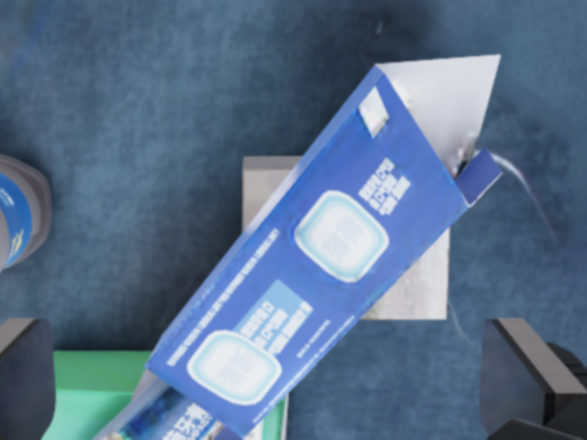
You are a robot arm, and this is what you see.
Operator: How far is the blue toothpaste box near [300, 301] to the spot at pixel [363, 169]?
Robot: 6.8 cm
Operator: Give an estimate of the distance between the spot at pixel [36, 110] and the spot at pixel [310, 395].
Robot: 23.6 cm
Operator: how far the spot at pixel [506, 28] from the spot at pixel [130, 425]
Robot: 30.1 cm
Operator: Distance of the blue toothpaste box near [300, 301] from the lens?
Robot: 35.0 cm
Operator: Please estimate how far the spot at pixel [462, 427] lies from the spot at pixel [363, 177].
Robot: 22.6 cm
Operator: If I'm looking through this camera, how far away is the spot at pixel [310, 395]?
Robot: 47.4 cm
